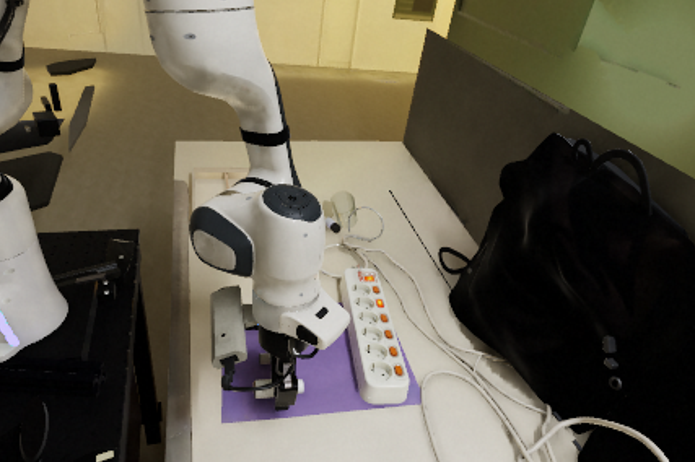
In this photo, of the white power strip at 386,361 and the black backpack at 622,290, the one closer to the camera is the black backpack.
The estimated width of the white power strip at 386,361 is 83 mm.
The physical width of the black backpack at 622,290 comes out to 414 mm.
